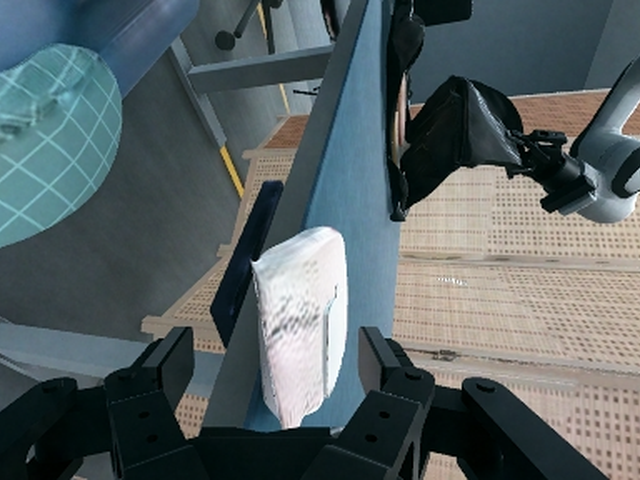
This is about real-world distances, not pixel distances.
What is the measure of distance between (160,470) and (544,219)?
149.6 centimetres

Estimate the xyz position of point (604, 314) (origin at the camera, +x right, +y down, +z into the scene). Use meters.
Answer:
(0.717, 0.188, 1.023)

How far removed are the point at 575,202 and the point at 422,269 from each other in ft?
1.83

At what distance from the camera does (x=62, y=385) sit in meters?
0.10

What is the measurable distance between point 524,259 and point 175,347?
135.9cm

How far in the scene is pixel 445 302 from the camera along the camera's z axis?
1113mm

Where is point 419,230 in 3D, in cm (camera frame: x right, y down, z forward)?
(35.6, -3.4, 140.9)

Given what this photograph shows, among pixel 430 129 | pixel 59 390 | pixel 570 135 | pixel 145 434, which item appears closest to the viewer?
pixel 145 434

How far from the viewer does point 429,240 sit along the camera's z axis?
4.543 ft

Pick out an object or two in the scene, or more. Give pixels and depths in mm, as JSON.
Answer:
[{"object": "black backpack", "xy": [454, 112], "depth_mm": 778}]

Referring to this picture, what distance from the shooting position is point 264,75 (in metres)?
1.24

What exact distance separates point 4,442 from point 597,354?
1.08 metres

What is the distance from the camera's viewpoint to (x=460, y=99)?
0.81 m

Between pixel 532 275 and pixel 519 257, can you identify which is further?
pixel 519 257

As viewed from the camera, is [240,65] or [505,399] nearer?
[505,399]

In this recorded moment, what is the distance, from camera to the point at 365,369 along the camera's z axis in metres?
0.14

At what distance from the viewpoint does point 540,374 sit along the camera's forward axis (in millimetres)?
865

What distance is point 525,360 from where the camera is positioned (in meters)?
0.88
